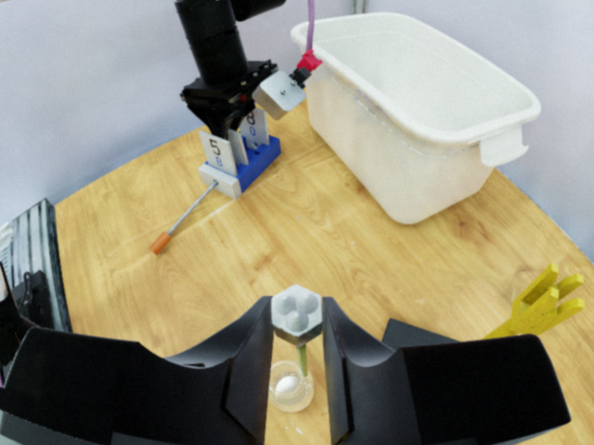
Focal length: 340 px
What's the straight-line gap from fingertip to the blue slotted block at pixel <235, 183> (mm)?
351 millimetres
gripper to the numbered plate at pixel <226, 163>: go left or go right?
Left
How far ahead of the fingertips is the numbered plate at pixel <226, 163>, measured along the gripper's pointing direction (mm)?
311 millimetres
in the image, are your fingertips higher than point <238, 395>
Yes
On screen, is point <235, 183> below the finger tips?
No
